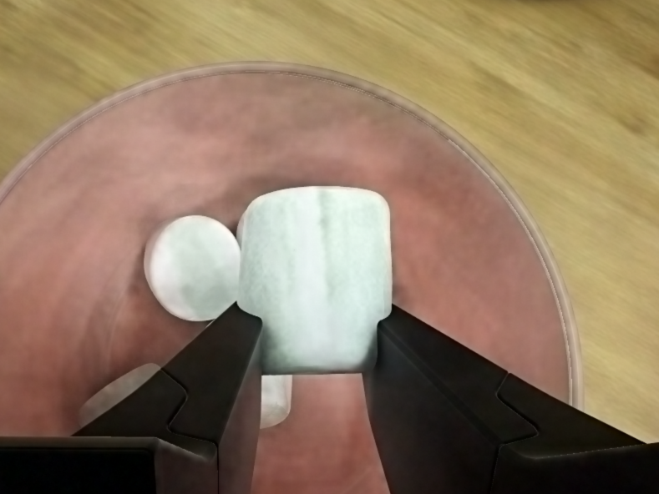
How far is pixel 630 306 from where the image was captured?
0.223 meters

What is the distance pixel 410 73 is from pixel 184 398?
0.186 meters

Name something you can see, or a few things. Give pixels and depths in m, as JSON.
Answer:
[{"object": "marshmallow", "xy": [321, 268], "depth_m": 0.096}]

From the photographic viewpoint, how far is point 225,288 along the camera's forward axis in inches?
6.82

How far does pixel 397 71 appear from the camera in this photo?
23.0 cm

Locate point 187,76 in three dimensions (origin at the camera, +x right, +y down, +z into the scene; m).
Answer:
(-0.029, -0.035, 0.127)

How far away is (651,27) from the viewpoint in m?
0.244

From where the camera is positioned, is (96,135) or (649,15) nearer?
(96,135)

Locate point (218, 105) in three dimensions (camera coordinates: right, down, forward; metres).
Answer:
(-0.026, -0.033, 0.144)

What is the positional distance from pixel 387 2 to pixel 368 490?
6.71 inches

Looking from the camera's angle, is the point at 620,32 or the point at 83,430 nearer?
the point at 83,430

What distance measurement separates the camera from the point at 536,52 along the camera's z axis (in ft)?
0.777

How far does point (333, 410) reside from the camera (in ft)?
0.648

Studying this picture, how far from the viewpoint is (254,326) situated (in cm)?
9.3

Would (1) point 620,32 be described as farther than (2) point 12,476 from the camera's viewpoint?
Yes

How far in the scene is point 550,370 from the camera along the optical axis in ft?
0.440

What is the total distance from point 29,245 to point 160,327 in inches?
2.48

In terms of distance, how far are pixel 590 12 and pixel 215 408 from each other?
0.758 feet
